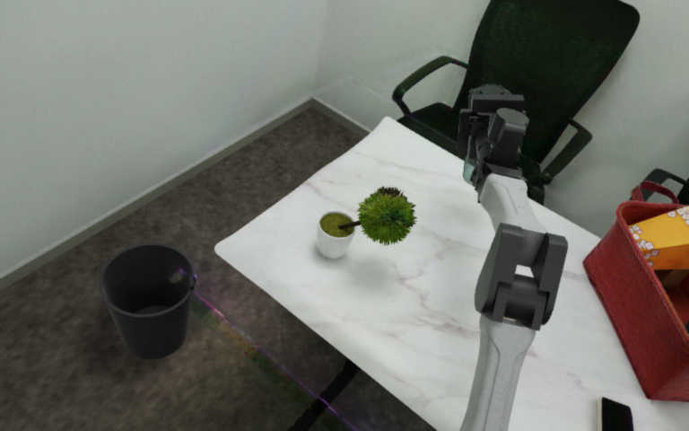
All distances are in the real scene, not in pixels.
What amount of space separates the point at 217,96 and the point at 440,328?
1428 mm

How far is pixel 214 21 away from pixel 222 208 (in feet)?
2.26

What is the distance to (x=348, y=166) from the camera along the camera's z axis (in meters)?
1.35

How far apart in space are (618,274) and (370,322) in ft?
1.70

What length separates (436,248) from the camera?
1.22 meters

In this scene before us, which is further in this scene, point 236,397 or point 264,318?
point 264,318

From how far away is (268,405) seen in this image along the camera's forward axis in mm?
1678

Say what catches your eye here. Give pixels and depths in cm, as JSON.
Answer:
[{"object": "small green artificial potted plant", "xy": [391, 224], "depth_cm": 102.2}, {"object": "red storage basket", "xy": [656, 329], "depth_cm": 102.0}]

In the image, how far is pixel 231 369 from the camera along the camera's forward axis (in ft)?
5.70

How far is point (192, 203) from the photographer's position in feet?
7.16

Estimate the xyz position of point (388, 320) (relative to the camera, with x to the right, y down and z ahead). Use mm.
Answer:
(82, 197, 1066)

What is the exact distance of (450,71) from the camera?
2197mm

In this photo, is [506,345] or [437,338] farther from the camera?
[437,338]

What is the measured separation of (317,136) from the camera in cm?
260.4

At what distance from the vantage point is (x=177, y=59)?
187.2 cm

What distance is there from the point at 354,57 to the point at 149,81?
3.131 ft

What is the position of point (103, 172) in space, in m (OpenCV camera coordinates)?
(-0.804, -0.142, 1.884)
